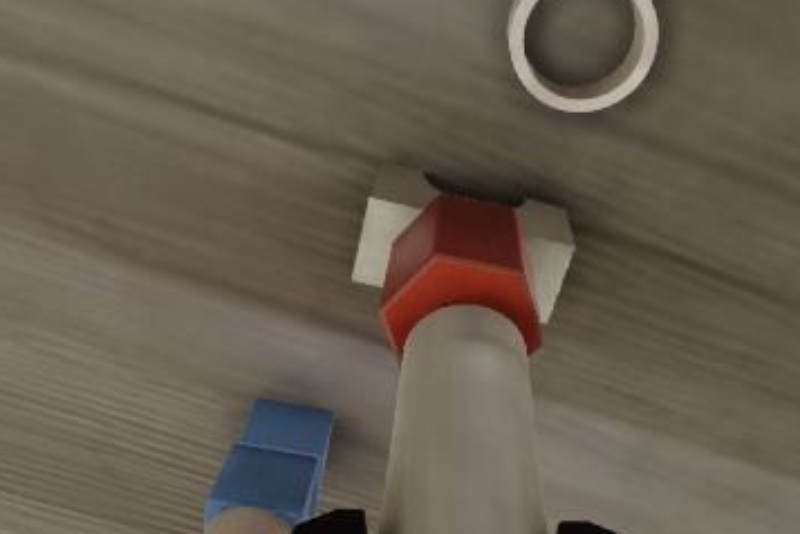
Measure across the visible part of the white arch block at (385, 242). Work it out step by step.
Actual size ≈ 3.8 cm
Opposite edges: (370, 284), (413, 170)
Size in pixels = √((413 − 370)² + (284 − 170)²) = 122 px
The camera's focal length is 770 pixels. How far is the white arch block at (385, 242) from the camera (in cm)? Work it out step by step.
Depth = focal length × actual size / size in pixels = 770 × 3.8 / 122 = 24.0 cm
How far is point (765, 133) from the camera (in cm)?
23.7
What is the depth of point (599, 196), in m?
0.246
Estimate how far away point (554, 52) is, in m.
0.225
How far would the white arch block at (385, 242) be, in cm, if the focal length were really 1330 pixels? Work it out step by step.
Depth = focal length × actual size / size in pixels = 1330 × 3.8 / 122 = 41.4 cm
